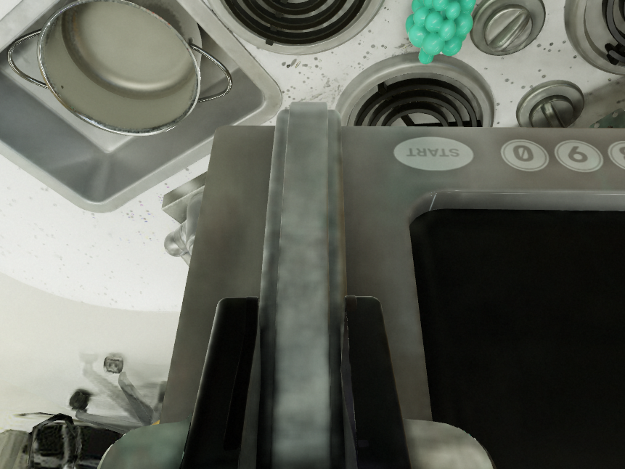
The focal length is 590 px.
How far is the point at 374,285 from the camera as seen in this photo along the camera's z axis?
0.151m

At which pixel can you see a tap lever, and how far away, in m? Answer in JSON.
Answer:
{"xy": [177, 245], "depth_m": 0.555}

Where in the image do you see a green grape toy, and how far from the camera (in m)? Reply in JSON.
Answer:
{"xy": [445, 11], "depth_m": 0.388}

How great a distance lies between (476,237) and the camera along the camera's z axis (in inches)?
6.75

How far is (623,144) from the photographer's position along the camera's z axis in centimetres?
18.5

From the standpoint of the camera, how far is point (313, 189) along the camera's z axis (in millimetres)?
128

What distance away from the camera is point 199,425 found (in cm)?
8.0

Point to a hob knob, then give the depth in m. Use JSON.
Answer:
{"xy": [501, 30], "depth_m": 0.425}

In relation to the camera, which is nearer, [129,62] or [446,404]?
[446,404]

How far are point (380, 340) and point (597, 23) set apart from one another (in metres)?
0.424

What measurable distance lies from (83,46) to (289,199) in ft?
1.549

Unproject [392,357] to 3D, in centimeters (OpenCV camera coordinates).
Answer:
(1.9, 2.9, 13.8)

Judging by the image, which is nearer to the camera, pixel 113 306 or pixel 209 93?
pixel 209 93

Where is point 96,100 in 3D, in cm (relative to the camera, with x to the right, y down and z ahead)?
(-19.4, -12.0, 52.7)

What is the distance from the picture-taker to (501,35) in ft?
1.387

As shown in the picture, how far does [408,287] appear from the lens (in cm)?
15.0

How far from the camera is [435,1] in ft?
1.260

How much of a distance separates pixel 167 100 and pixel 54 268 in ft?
0.863

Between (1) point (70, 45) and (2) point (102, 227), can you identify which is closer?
(1) point (70, 45)

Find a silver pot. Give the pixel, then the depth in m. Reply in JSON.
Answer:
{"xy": [142, 32], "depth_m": 0.514}

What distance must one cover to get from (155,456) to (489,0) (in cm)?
41.5
